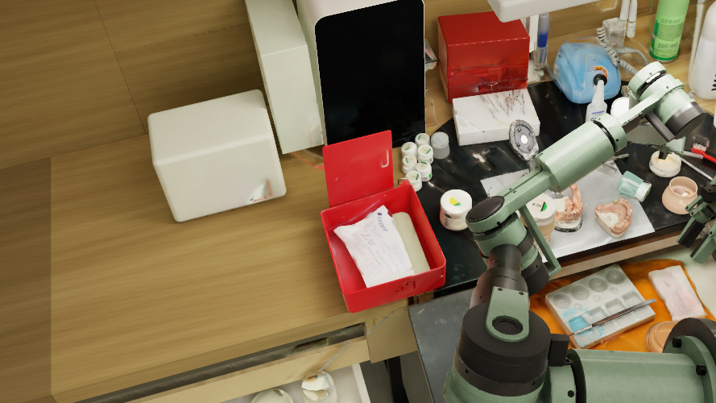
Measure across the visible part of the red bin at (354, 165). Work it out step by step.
True span ≈ 28.7 cm
Edges: (354, 138), (400, 299)
Span in the image = √((400 − 354)² + (299 − 138)²) = 167 px
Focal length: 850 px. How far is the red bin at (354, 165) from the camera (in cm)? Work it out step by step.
Depth = focal length × true span / span in the image = 850 × 28.7 / 167 = 146.1 cm
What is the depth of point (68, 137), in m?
1.756
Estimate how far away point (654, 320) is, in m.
1.609
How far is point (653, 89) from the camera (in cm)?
119.2
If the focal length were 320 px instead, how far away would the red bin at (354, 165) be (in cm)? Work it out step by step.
Depth = focal length × true span / span in the image = 320 × 28.7 / 167 = 55.0 cm
